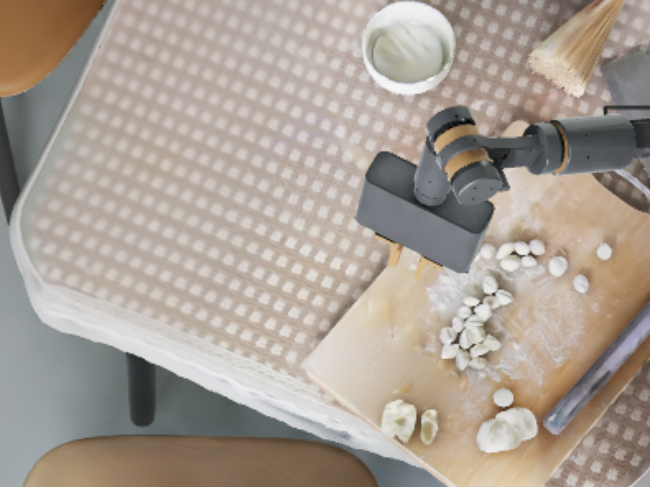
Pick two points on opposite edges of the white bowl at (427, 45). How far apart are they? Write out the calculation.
True span ≈ 10.9 cm
Edge pixels: (362, 47), (455, 47)
Apparent span = 455 − 362 = 93 px
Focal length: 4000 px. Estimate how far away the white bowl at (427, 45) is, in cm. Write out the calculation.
Depth = focal length × true span ÷ apparent span = 4000 × 10.9 ÷ 93 = 468.8 cm
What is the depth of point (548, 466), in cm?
449.4
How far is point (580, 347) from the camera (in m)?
4.54
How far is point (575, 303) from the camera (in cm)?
456.1
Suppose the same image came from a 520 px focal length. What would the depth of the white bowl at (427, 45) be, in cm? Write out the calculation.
Depth = focal length × true span ÷ apparent span = 520 × 10.9 ÷ 93 = 60.9 cm
